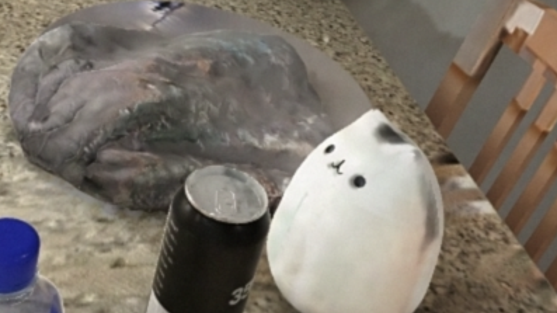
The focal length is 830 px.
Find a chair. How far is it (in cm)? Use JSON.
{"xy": [519, 25], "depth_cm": 104.7}
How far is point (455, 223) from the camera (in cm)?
75.6
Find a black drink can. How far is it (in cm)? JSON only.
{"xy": [213, 271], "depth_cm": 51.4}
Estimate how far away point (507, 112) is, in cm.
105.0
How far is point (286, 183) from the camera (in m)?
0.716
